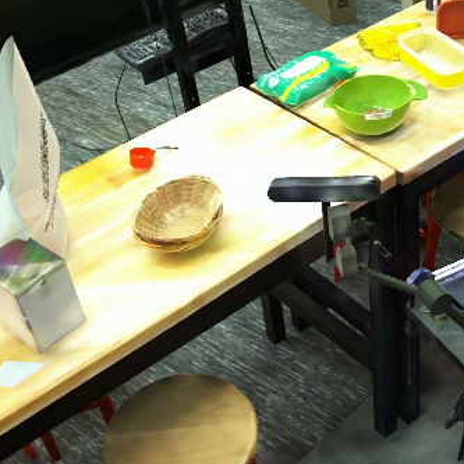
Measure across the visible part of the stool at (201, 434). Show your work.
Physical size ≈ 34.0 cm
Endpoints: (104, 434), (258, 434)
Apparent size = 258 − 104 = 154 px
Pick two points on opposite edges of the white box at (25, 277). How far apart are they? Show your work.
Physical size ≈ 20.9 cm
Endpoints: (9, 242), (56, 342)
Apparent size = √((56 − 9)² + (342 − 242)²) = 110 px
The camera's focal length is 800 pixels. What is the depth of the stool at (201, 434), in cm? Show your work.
Depth = focal length × physical size / apparent size = 800 × 34.0 / 154 = 176.6 cm
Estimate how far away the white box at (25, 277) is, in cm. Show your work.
Depth = focal length × physical size / apparent size = 800 × 20.9 / 110 = 152.0 cm
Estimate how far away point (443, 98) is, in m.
2.027
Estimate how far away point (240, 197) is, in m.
1.818
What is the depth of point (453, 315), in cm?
122.8
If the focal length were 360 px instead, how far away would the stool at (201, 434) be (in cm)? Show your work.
Depth = focal length × physical size / apparent size = 360 × 34.0 / 154 = 79.5 cm
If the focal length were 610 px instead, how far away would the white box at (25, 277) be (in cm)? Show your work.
Depth = focal length × physical size / apparent size = 610 × 20.9 / 110 = 115.9 cm
